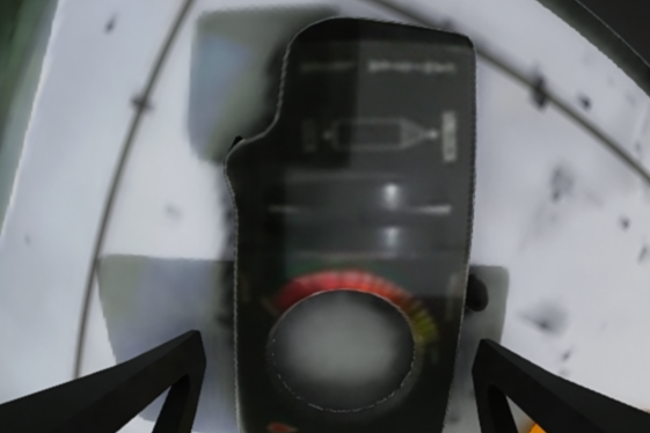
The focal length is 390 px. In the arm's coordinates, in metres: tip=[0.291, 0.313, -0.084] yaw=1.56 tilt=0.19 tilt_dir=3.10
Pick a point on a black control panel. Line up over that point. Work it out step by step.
Black control panel: pixel (408, 134)
Going straight down, the gripper lands at: (340, 345)
Offset right in the picture ≈ 0.015 m
Offset up in the picture ≈ 0.065 m
Picture right, in the arm's axes = (cos(yaw), sin(yaw)) = (cos(1.56), sin(1.56)) = (0.011, 1.000)
Picture up, in the arm's axes = (-sin(yaw), cos(yaw)) = (-1.000, 0.011)
Move = offset right · picture right + offset up · picture up = 0.015 · (0.011, 1.000) + 0.065 · (-1.000, 0.011) = (-0.065, 0.016) m
Goal = tip + move = (0.291, 0.313) + (-0.065, 0.016) = (0.226, 0.329) m
Distance to move = √((-0.065)² + 0.016²) = 0.067 m
Lined up before the move (within 0.02 m)? 0.067 ≥ 0.02, so no
